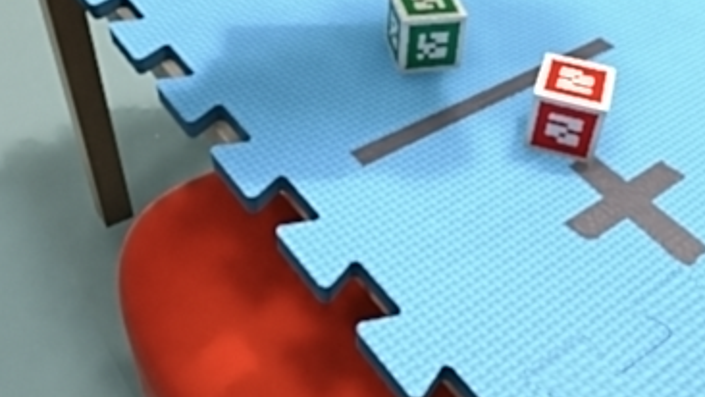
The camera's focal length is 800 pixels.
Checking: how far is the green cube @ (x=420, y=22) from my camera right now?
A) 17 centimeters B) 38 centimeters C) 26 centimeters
B
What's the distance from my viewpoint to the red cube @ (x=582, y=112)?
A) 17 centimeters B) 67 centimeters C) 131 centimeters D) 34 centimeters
D
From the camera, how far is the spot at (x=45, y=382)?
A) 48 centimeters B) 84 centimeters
B
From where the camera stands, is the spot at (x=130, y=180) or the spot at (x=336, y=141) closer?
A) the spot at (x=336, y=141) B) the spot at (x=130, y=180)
A
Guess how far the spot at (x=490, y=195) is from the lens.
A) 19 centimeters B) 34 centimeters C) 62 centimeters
B
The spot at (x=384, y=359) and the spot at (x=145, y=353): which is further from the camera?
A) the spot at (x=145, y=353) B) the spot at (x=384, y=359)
A
